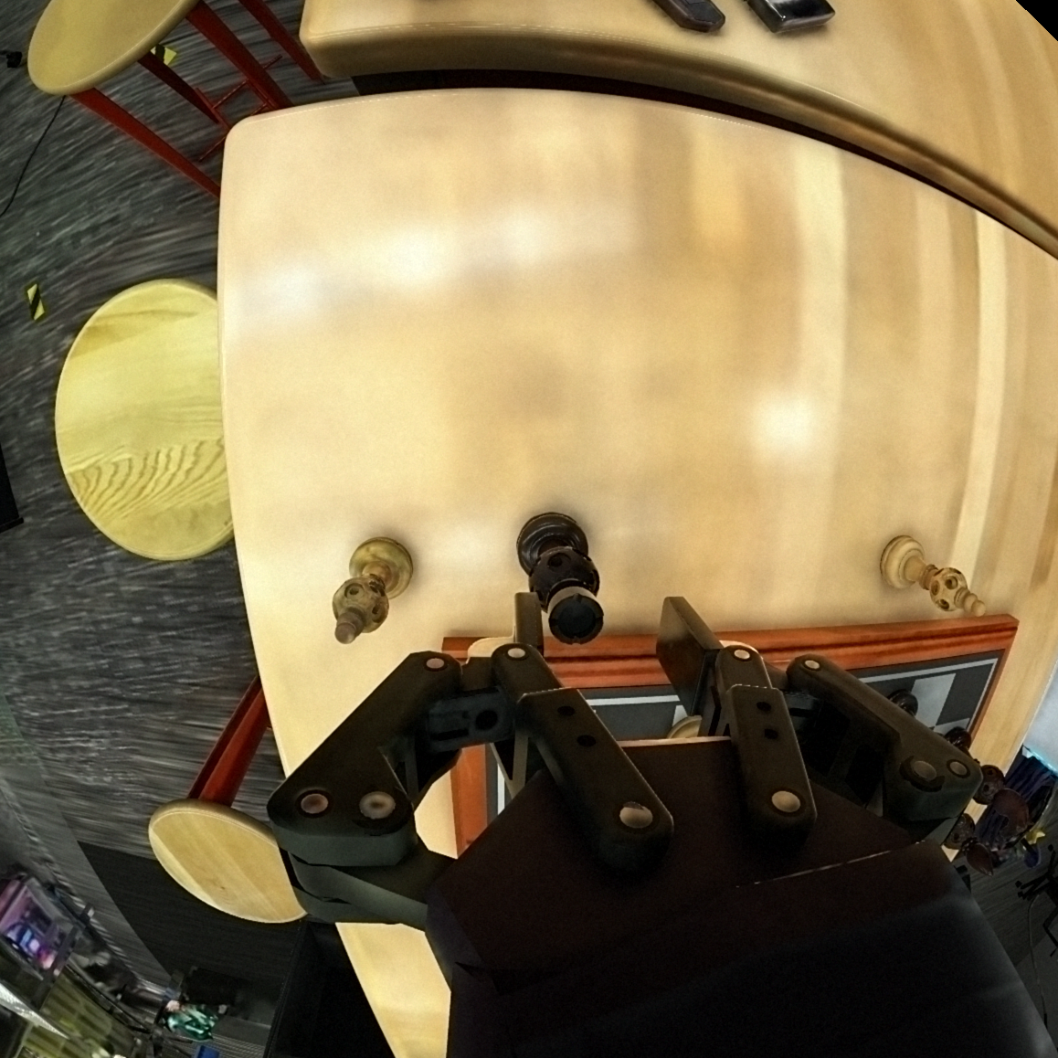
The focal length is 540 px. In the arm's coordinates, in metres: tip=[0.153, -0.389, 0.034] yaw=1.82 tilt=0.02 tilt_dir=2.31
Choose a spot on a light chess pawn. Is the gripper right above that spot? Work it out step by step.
Light chess pawn: at (945, 584)
Spot straight below the gripper: (591, 601)
Gap right in the picture ≈ 0.179 m
Gap up in the picture ≈ 0.007 m
Picture right, in the arm's axes = (cos(yaw), sin(yaw)) = (cos(1.82), sin(1.82)) = (-0.247, 0.969)
Picture up, in the arm's axes = (-sin(yaw), cos(yaw)) = (-0.969, -0.247)
Move = gap right · picture right + gap up · picture up = 0.179 · (-0.247, 0.969) + 0.007 · (-0.969, -0.247) = (-0.051, 0.172) m
Goal = tip + move = (0.153, -0.389) + (-0.051, 0.172) = (0.102, -0.217) m
Distance to move = √((-0.051)² + 0.172²) = 0.179 m
Lined up (within 0.02 m)? 0.179 ≥ 0.02, so no
